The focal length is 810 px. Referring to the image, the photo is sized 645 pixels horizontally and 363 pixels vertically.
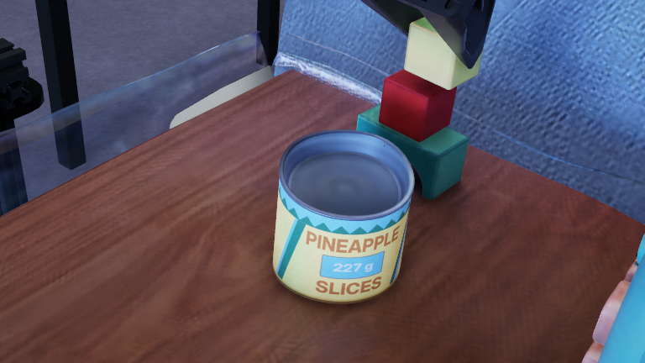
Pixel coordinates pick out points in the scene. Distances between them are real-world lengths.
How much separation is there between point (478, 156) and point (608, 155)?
0.17 metres

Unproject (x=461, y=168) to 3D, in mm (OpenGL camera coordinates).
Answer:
(81, 8, -473)

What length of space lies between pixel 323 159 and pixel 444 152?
3.18 inches

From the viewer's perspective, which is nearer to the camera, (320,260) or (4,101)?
(320,260)

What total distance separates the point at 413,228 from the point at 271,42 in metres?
1.62

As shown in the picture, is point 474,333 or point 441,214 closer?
point 474,333

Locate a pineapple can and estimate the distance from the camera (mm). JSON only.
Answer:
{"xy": [354, 227], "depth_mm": 362}

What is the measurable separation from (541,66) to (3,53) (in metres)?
0.40

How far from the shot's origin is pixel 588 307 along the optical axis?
401 mm

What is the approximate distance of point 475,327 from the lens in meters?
0.39

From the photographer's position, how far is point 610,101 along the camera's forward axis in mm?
609

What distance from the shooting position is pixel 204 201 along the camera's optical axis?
0.45m

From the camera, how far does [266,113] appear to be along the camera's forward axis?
0.53m

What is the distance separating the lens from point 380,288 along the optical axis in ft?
1.29

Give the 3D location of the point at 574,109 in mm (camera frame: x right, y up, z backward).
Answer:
(195, 55, -627)

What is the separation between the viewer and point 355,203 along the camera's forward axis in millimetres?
381

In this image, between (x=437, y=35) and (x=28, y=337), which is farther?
(x=437, y=35)

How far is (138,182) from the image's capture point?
45.9 centimetres
